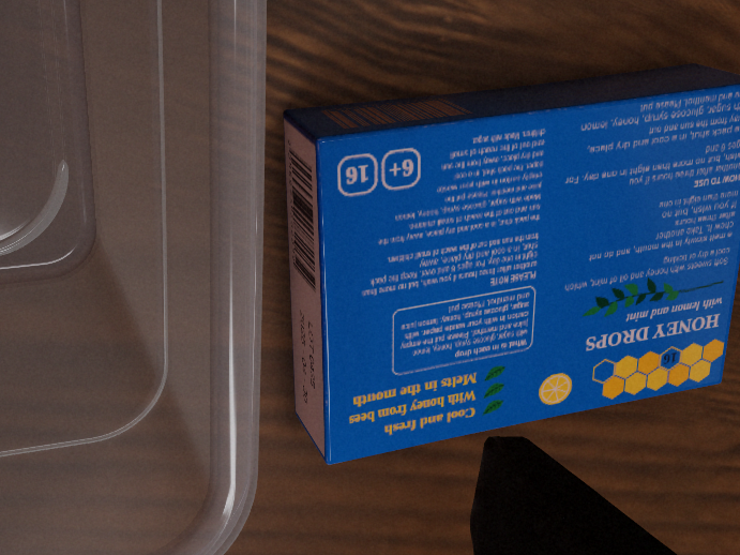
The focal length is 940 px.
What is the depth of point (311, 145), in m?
0.200
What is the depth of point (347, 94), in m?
0.221
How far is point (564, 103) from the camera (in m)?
0.213
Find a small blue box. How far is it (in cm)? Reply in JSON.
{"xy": [442, 223], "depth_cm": 21.1}
